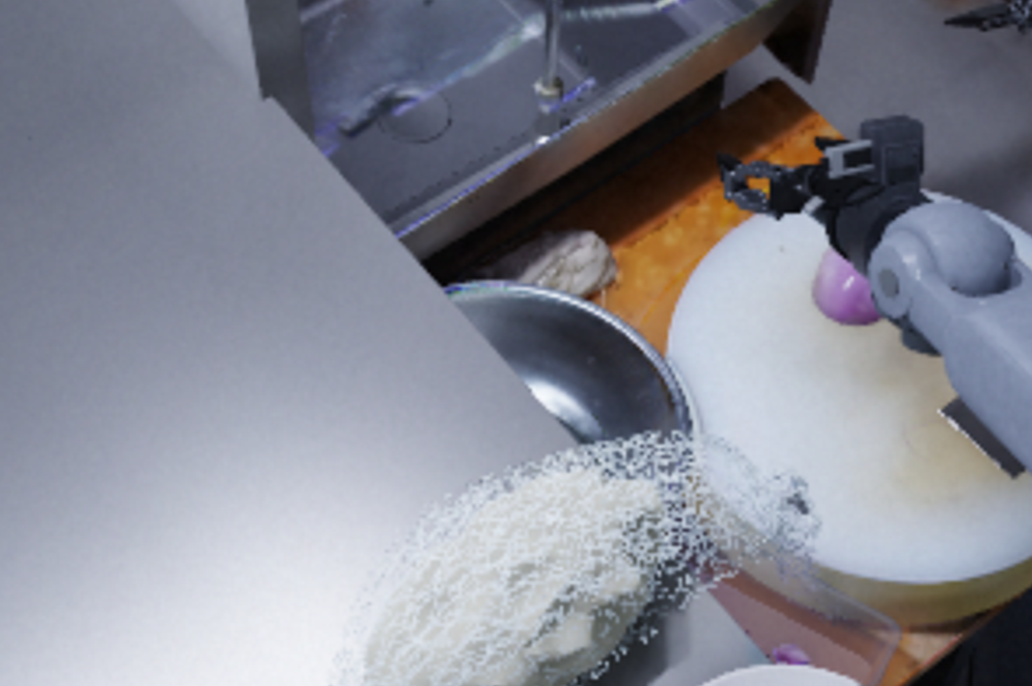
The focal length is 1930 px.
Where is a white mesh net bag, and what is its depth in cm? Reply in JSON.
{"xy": [578, 565], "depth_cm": 116.6}
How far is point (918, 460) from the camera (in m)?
1.721
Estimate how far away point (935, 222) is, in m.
1.340
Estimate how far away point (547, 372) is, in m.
1.813
